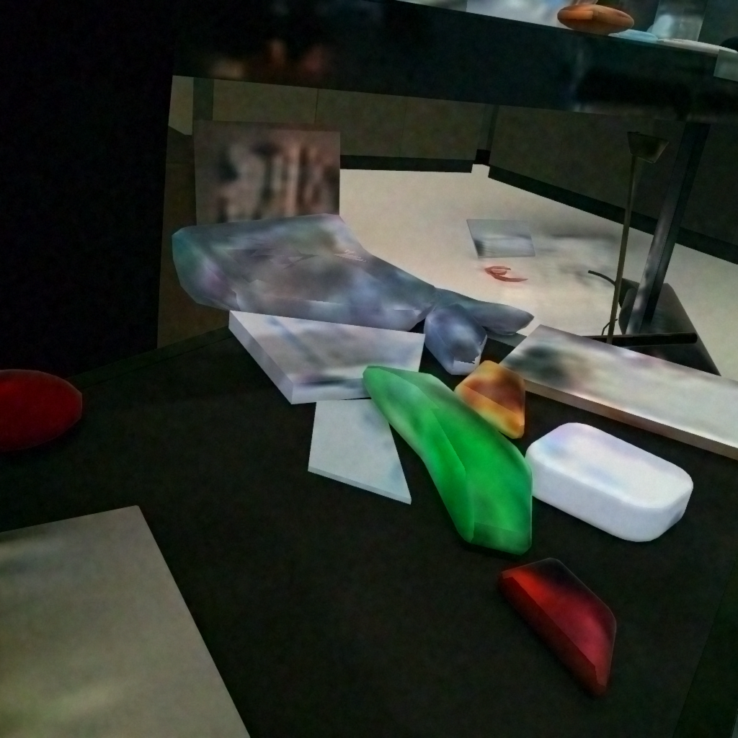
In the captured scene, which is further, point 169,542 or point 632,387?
point 632,387

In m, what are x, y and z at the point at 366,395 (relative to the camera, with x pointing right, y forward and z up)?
(-0.001, 0.301, -0.011)

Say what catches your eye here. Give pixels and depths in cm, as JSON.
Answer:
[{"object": "flat whitish slab", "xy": [671, 392], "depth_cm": 32.8}, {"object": "green toy", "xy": [494, 499], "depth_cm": 21.3}, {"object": "small red toy", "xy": [588, 620], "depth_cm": 18.1}, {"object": "small white box", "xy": [584, 456], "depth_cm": 24.8}]

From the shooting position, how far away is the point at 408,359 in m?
0.319

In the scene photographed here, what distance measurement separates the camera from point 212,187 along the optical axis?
24.30 inches

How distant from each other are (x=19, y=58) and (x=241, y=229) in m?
0.120

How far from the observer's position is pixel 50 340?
348 mm

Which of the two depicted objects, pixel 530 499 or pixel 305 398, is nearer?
pixel 530 499

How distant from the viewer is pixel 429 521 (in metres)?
0.230

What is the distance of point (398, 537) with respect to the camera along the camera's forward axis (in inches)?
8.70

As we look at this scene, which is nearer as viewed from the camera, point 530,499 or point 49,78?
point 530,499

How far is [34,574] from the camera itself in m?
0.170

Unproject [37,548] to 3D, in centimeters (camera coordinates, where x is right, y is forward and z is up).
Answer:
(-7.9, 17.8, -4.3)

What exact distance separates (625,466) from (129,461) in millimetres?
162

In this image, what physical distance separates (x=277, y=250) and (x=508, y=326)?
4.90 inches

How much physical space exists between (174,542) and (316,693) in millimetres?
63

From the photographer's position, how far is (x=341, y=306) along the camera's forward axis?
0.361 metres

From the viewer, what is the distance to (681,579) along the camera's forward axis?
0.722 ft
